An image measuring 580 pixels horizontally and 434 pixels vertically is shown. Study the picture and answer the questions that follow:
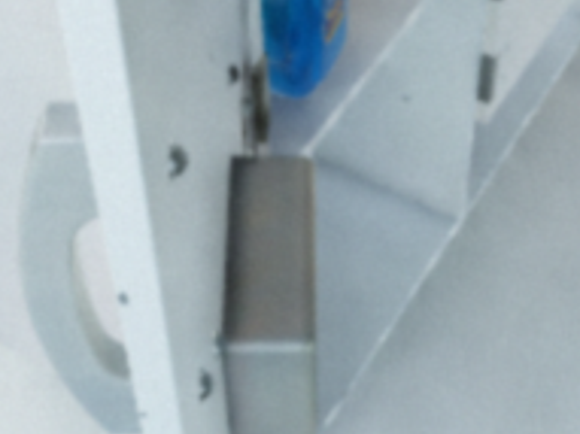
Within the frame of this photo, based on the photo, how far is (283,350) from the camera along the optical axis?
0.47m

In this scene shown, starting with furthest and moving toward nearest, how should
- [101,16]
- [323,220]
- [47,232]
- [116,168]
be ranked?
[323,220]
[47,232]
[116,168]
[101,16]

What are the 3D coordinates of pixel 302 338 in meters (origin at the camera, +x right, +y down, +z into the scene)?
(0.004, 0.040, 0.468)

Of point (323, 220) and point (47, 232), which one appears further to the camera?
point (323, 220)

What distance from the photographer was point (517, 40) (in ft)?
3.05

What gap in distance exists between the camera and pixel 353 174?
105.7 centimetres

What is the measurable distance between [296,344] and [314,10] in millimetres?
242

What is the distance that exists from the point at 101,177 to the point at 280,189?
24.4 cm

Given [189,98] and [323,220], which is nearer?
[189,98]

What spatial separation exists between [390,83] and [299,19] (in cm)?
30.2

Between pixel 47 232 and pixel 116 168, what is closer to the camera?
pixel 116 168

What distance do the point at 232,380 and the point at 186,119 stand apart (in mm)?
157

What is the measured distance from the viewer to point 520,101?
43.13 inches

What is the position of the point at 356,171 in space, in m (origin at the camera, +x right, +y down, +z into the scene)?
(0.050, -0.034, 1.055)

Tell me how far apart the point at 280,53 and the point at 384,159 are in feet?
1.20

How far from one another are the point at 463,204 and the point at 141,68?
77.6 cm

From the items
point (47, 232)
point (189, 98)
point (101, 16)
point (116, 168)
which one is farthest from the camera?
point (189, 98)

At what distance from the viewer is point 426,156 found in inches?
39.16

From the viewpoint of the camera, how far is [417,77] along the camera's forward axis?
938 millimetres

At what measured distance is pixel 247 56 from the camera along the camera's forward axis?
1.952ft

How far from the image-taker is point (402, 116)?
0.98 metres

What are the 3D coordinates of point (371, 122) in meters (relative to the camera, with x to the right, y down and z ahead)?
(0.058, -0.067, 1.002)

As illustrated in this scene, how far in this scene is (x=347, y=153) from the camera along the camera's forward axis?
1.04m
